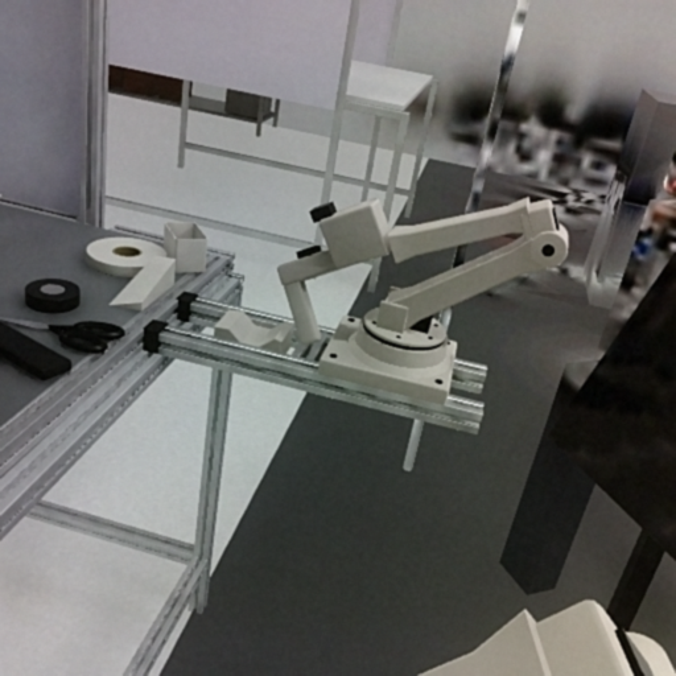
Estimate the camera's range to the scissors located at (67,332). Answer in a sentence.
The camera sees the scissors located at (67,332) at a depth of 89.0 cm.
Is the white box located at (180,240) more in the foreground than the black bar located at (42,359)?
no
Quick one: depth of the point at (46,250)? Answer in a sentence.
The camera is separated from the point at (46,250) by 111.3 cm.
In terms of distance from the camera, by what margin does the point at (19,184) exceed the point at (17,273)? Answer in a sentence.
Taking the point at (17,273) as the reference, the point at (19,184) is farther away by 25.2 cm.
